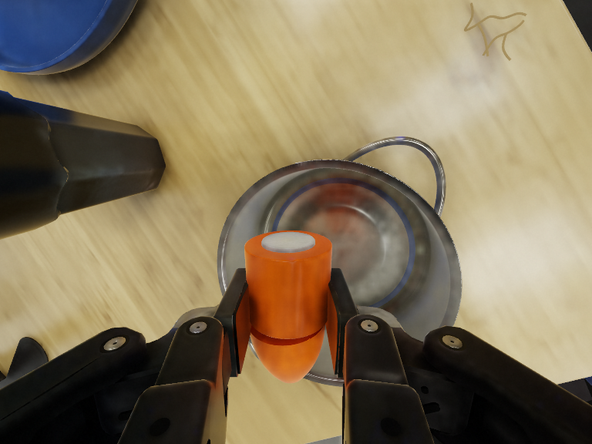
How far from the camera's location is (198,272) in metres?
0.224

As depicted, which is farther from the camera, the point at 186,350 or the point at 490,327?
the point at 490,327

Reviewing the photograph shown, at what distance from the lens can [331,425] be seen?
0.727ft

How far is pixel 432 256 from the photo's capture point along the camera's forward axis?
0.504 ft

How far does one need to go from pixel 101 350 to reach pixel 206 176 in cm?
15.5

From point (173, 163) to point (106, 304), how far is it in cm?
16.9

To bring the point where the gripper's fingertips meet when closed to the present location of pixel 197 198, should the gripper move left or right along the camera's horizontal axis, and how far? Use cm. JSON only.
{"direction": "left", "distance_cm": 7.4}

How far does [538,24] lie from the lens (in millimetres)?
130

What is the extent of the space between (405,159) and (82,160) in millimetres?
181

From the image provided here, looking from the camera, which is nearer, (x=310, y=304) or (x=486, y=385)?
(x=486, y=385)

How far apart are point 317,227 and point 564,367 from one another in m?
0.173

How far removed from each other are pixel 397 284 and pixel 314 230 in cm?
6.5

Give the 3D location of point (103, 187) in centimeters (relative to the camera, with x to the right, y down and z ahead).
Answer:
(-11.6, -2.1, 16.1)

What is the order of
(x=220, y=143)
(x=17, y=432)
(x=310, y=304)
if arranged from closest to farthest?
(x=17, y=432), (x=310, y=304), (x=220, y=143)

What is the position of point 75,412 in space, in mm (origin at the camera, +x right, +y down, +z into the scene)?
(-51, 44, 61)

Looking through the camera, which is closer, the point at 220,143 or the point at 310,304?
the point at 310,304

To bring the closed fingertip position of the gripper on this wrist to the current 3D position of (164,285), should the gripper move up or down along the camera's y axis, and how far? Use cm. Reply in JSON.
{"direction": "down", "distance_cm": 2.9}

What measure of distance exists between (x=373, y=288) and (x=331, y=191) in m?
0.072

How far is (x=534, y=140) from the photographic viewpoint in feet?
0.463

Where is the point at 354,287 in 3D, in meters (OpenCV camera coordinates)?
(0.040, 0.045, 0.184)

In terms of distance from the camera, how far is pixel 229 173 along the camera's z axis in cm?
19.5

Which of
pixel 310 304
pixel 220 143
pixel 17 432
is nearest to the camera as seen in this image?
pixel 17 432

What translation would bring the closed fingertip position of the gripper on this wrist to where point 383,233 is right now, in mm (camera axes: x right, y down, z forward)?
(59, -21, 55)

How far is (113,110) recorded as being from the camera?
0.209 meters

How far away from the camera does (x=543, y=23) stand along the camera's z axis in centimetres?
13.0

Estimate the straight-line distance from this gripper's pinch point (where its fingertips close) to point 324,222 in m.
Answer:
0.074

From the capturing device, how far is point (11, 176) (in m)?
0.110
